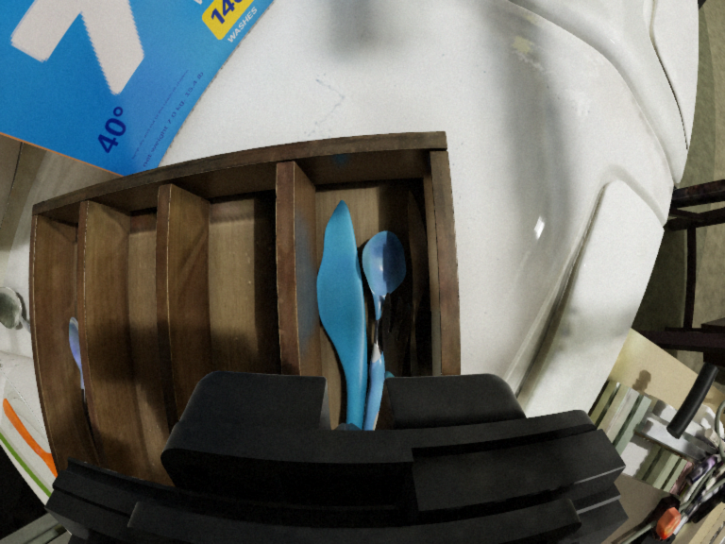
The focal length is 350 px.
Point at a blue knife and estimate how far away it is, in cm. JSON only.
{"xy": [334, 297], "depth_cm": 18.6}
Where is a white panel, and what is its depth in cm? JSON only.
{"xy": [589, 349], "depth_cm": 21.6}
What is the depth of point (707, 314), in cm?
97.2
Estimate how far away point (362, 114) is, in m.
0.200
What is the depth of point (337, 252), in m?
0.188
